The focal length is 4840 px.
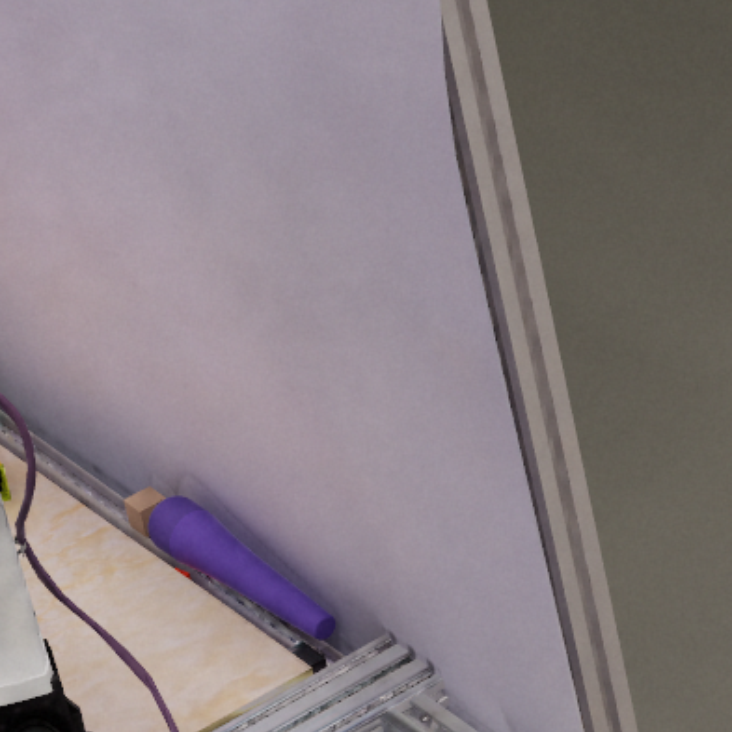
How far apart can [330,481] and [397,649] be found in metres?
0.154

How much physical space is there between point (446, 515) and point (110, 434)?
659mm

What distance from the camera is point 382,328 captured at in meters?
3.743

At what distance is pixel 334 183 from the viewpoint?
369.5 cm

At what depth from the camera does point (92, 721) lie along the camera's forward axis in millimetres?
4026

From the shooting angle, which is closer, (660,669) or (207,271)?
(207,271)

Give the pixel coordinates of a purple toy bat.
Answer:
[179, 533]

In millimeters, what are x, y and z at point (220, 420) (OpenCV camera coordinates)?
(-125, 46, 4153)

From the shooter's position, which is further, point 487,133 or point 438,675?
point 438,675

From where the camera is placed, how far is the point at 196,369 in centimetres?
414.3

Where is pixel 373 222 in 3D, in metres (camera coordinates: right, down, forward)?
(0.006, -0.109, 3.667)

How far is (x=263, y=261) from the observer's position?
3.885 metres

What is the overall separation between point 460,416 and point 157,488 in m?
0.722

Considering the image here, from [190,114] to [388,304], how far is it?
0.889 ft

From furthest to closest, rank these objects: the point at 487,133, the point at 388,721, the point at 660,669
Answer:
the point at 660,669 > the point at 388,721 > the point at 487,133

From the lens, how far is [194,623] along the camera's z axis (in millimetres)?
4120

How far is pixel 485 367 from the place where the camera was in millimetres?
3616

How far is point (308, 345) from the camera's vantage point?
3.890 metres
